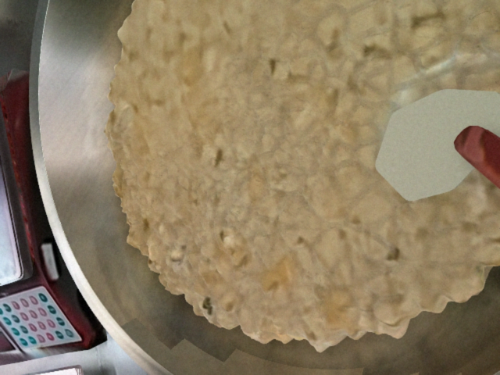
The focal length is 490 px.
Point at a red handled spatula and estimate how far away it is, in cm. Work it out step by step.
Location: (432, 151)
Edge pixels: (437, 91), (437, 194)
Size in the image = 194 - 91 = 103 px
Real size ≈ 6.0 cm
Distance from the camera = focal length × real size / size in the image = 490 × 6.0 / 103 = 28.5 cm
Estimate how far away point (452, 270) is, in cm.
29.2
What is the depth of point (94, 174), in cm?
45.2
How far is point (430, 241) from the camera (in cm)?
30.0
